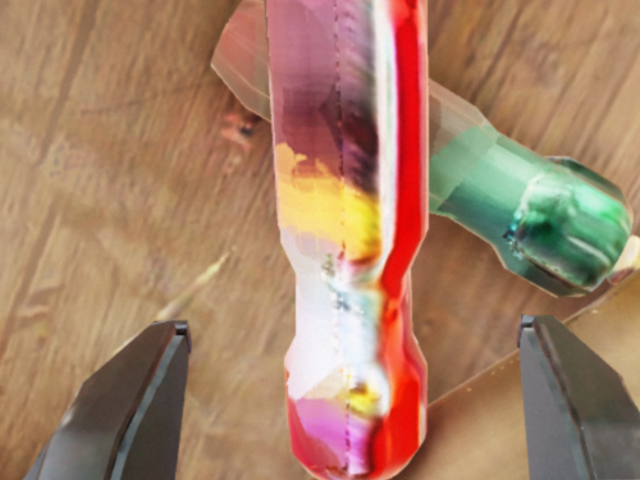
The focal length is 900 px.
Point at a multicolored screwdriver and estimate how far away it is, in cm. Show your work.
Location: (361, 123)
Edge pixels: (275, 177), (428, 170)
Apparent size = √((428 - 275)² + (177 - 170)²) = 153 px
Physical size ≈ 2.4 cm
Depth = focal length · physical size / apparent size = 900 · 2.4 / 153 = 14.1 cm
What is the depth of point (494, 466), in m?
0.156
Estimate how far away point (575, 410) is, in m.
0.098
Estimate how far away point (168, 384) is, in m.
0.113
